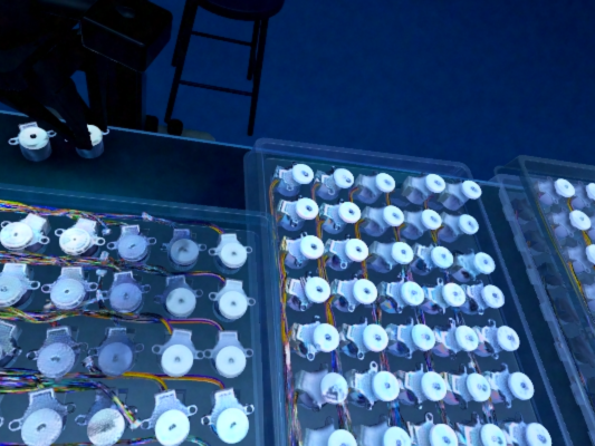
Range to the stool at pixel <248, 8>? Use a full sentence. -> The stool at pixel <248, 8> is at a depth of 109.0 centimeters.
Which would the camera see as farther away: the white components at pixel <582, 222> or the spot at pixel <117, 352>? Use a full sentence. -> In terms of distance to the camera, between the white components at pixel <582, 222> and the spot at pixel <117, 352> the larger belongs to the white components at pixel <582, 222>.
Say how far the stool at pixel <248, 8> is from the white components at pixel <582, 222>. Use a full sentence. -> In the real scene, the stool at pixel <248, 8> and the white components at pixel <582, 222> are separated by 93.6 centimeters, point to point.
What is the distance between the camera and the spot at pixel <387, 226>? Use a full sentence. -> In this image, the depth of the spot at pixel <387, 226> is roughly 42.8 centimeters.
